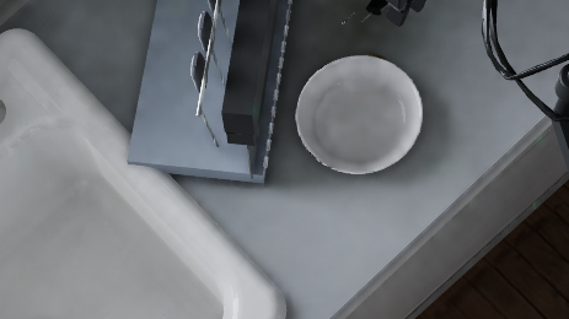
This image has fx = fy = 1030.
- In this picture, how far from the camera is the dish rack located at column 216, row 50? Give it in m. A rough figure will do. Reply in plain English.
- The range from the camera to the dish rack located at column 216, row 50 is 1.3 meters.
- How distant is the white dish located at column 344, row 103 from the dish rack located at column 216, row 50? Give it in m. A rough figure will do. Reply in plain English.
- A straight line from the dish rack located at column 216, row 50 to the white dish located at column 344, row 103 would be 0.2 meters long.
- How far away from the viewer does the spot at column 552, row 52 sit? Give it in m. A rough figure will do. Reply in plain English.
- Looking through the camera, the spot at column 552, row 52 is about 1.3 meters away.
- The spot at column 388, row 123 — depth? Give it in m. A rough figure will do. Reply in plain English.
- The spot at column 388, row 123 sits 1.3 meters from the camera.
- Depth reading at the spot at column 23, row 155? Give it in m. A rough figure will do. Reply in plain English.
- Judging by eye, the spot at column 23, row 155 is 1.4 meters from the camera.
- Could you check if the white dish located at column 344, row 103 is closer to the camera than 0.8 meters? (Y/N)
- N
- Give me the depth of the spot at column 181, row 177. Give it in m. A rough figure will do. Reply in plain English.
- Looking through the camera, the spot at column 181, row 177 is about 1.3 meters away.
